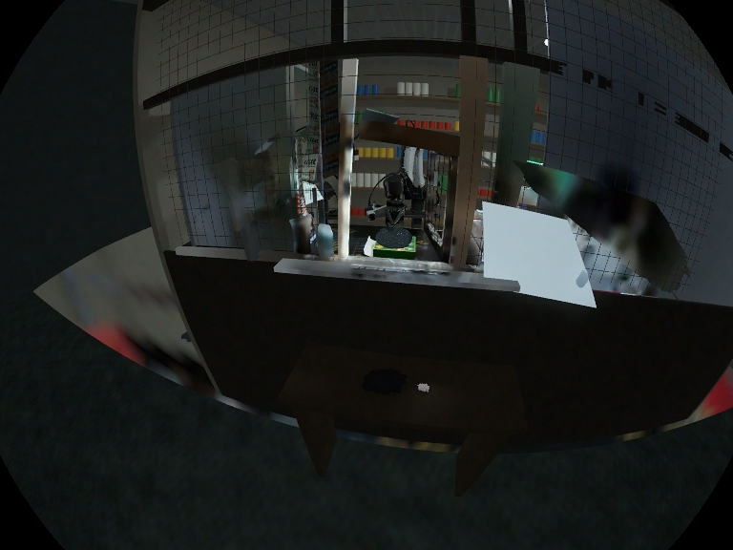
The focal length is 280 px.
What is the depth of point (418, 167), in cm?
116.9
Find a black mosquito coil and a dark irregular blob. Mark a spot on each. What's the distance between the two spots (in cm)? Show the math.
Black mosquito coil: pixel (387, 239), depth ≈ 93.0 cm
Dark irregular blob: pixel (383, 381), depth ≈ 84.9 cm
Gap across the image ≈ 45.7 cm
Depth gap = 93.0 - 84.9 = 8.1 cm
Total distance = sqrt(gap across the image^2 + depth gap^2) = sqrt(45.7^2 + 8.1^2) = 46.4 cm
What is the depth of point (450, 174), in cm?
73.5
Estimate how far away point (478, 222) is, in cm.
89.5
